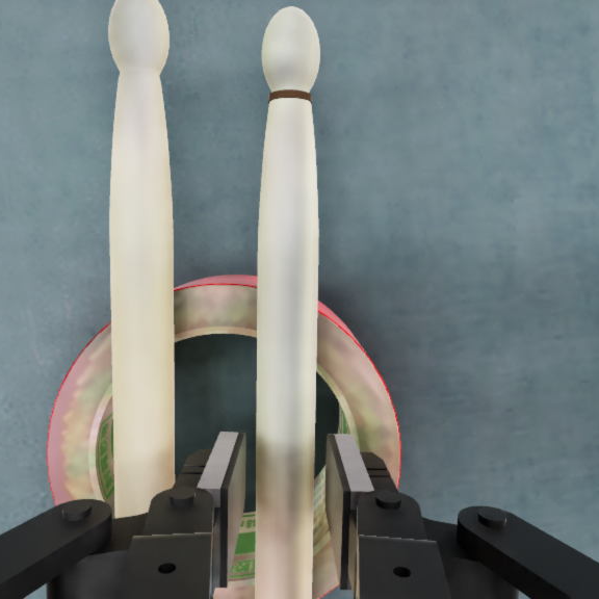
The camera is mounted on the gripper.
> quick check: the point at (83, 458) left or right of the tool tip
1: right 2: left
2: left
